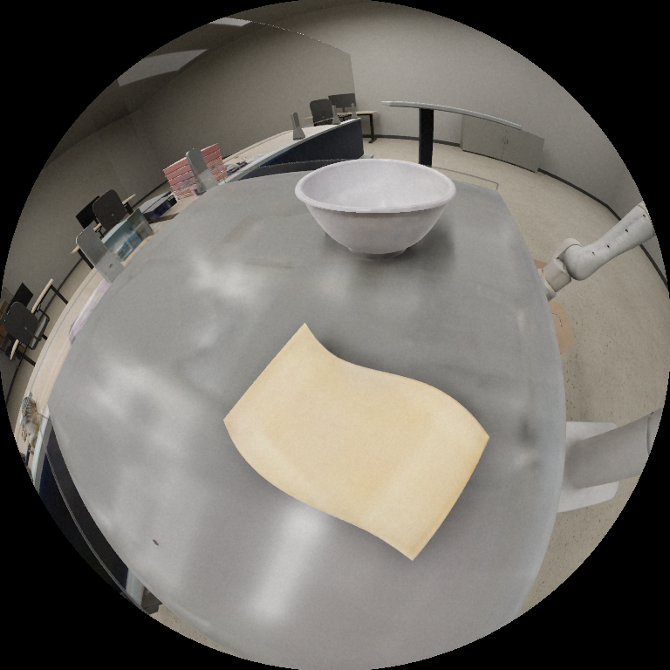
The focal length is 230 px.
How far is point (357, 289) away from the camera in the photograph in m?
0.18

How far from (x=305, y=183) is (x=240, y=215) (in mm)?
176

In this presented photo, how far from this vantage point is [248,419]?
104 millimetres

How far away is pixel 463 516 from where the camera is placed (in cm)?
8.4

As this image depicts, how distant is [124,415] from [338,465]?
0.657 feet

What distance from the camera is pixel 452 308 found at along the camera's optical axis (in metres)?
0.16

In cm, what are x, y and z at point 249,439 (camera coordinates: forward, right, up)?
(9.8, -4.1, -5.0)

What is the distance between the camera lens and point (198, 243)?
10.64 inches

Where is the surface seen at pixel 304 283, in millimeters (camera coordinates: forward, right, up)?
(190, -26, 43)

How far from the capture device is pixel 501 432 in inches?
4.14

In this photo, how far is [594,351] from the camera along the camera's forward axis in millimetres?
846

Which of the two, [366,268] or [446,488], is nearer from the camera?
[446,488]

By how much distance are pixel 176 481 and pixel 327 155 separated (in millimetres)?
1606

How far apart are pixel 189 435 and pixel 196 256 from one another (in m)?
0.22

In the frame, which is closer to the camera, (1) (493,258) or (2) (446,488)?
(2) (446,488)

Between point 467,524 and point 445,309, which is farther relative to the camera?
point 445,309

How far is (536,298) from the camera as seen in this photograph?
0.15m
